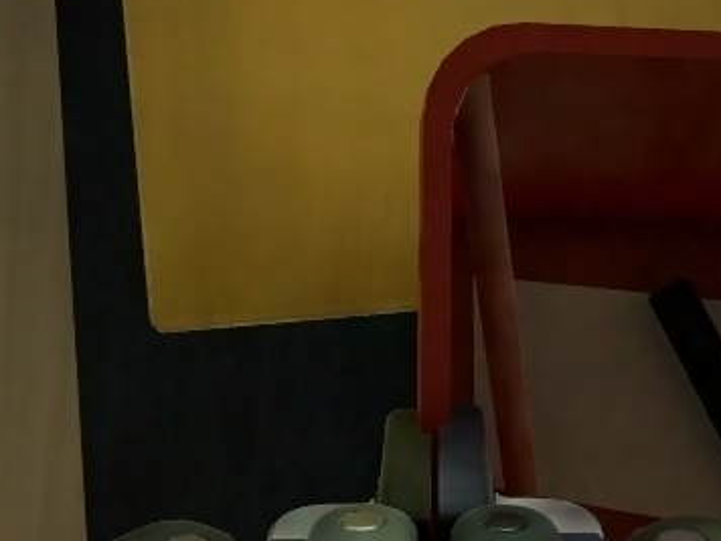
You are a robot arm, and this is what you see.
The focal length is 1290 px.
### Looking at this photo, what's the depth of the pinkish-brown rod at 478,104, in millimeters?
~181 millimeters

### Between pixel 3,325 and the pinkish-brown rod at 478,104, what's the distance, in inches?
~44.1 inches

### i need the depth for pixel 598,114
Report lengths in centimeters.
~20.4 centimeters

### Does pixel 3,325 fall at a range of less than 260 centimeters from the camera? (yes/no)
yes

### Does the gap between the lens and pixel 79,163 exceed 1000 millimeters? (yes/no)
no

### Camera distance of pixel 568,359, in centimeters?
~26.6 centimeters

